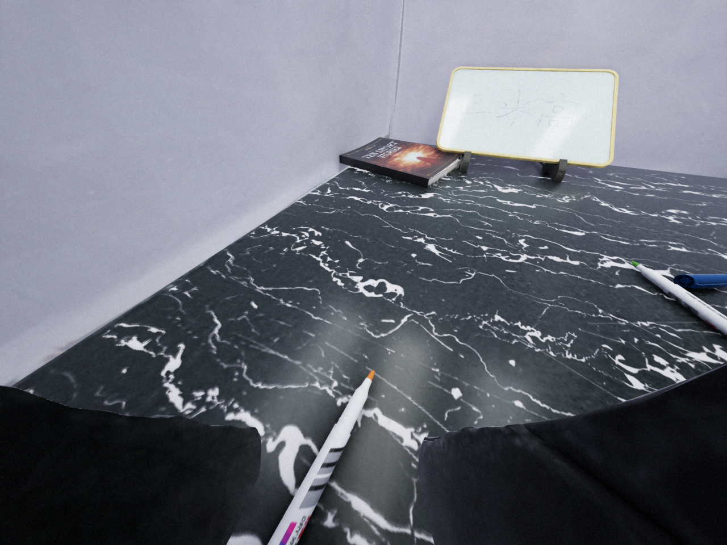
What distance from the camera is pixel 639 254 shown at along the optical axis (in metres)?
0.238

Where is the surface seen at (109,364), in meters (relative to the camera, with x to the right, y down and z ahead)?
(-0.171, 0.062, 0.147)

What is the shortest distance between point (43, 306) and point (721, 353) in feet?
1.567

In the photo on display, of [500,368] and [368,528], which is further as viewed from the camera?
[500,368]

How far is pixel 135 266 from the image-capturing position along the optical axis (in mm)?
191

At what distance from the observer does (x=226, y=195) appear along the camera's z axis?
0.251 metres

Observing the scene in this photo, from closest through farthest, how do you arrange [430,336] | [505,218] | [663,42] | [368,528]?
[368,528] → [430,336] → [505,218] → [663,42]

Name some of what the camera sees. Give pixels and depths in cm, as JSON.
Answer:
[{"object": "whiteboard", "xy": [560, 103], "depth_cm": 41.4}, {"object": "white pen", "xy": [288, 527], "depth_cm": 8.8}, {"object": "blue pen cap", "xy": [696, 279], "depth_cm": 19.4}, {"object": "book", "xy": [370, 155], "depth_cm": 44.7}]

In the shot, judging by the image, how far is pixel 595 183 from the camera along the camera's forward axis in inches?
15.22

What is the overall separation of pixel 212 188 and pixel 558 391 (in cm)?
34.3

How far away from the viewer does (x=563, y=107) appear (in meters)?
0.412

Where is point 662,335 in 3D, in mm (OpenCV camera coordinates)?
(228, 48, 166)

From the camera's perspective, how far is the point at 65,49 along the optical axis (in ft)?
0.431

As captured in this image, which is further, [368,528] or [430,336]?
[430,336]

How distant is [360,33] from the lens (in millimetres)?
403

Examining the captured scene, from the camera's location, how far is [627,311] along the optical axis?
181mm

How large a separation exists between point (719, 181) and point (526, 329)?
2.011ft

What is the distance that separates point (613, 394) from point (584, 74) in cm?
60.3
